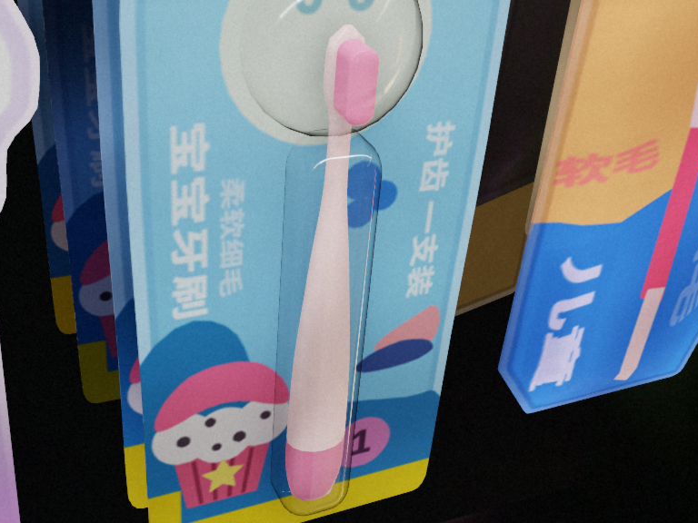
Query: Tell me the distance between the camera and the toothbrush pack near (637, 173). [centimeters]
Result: 27.5 cm
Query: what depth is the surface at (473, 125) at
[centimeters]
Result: 23.4 cm
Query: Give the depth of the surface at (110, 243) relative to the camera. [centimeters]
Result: 23.5 cm
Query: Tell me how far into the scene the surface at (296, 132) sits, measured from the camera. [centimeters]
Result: 21.4 cm
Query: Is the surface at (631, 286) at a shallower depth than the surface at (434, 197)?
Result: No
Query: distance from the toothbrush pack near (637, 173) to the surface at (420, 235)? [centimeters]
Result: 7.3 cm
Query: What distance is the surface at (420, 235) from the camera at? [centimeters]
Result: 24.5 cm
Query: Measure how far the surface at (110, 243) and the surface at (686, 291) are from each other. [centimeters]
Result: 18.1 cm
